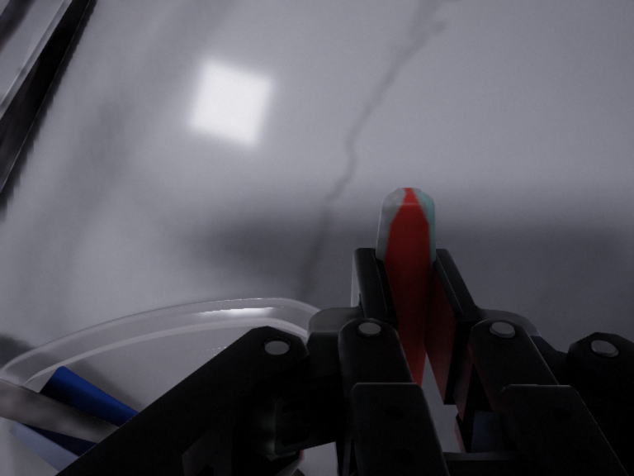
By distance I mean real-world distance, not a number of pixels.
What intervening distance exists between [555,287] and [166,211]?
17.4cm

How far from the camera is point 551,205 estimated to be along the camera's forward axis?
28.9cm

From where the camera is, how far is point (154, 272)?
0.938 ft

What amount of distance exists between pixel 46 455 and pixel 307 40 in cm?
20.4

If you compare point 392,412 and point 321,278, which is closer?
point 392,412

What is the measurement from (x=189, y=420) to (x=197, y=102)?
0.197 meters

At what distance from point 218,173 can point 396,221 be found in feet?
0.463

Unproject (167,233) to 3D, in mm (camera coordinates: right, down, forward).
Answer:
(-64, -2, 284)

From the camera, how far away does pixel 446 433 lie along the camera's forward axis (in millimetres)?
300

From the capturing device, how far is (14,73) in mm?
243

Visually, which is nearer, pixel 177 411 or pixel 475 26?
pixel 177 411

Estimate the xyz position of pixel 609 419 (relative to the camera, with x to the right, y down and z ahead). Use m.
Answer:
(0.055, 0.034, 0.124)

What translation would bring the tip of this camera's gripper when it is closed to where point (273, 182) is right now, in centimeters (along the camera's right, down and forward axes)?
(-4.0, -3.5, 10.9)

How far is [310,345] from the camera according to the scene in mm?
132

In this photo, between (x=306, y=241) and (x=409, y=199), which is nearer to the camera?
(x=409, y=199)

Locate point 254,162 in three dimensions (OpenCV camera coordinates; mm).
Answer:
(-27, -32, 282)

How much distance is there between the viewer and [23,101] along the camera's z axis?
0.889ft

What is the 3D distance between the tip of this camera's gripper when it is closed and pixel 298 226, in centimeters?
11.6

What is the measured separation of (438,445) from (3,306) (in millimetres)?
245

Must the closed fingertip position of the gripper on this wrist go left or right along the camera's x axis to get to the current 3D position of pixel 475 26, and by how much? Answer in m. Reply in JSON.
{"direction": "right", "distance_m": 0.045}

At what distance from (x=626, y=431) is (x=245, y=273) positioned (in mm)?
183

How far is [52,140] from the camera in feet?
0.910

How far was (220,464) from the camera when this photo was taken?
10.8 cm

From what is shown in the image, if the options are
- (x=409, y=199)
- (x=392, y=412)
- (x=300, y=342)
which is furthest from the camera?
(x=409, y=199)

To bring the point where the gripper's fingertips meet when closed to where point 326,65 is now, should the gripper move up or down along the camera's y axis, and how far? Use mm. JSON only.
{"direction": "up", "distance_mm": 84}

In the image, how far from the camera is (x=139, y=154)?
279 mm

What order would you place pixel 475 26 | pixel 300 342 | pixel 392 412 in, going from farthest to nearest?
pixel 475 26
pixel 300 342
pixel 392 412
